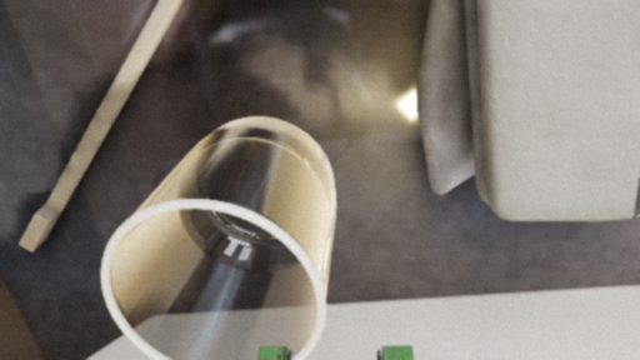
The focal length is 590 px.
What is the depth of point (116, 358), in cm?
26.9
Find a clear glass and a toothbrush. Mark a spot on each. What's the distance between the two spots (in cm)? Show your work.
Clear glass: pixel (204, 234), depth ≈ 25.8 cm
Toothbrush: pixel (143, 44), depth ≈ 23.8 cm
Difference in the image plane ≈ 8.1 cm
Depth difference = 25.8 − 23.8 = 2.0 cm
Distance = √(difference in the image plane² + depth difference²) = √(8.1² + 2.0²) = 8.3 cm
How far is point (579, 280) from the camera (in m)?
0.269
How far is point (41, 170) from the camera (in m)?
0.280
